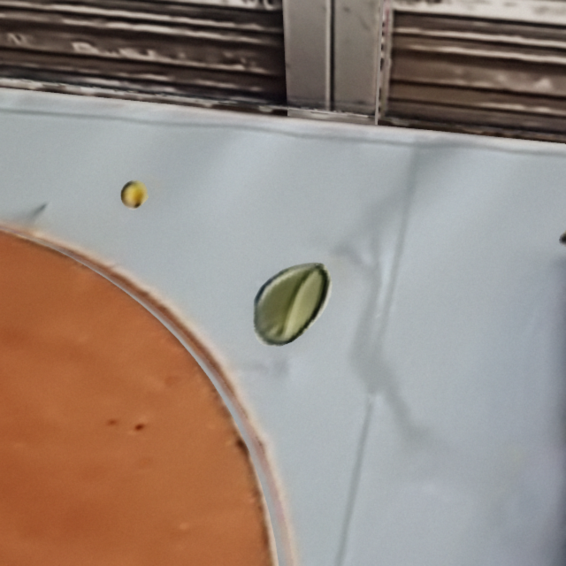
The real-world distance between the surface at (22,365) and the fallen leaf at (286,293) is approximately 5.5 in.
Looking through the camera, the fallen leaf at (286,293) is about 18.5 in away.
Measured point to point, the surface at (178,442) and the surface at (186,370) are 1.6 in apart.
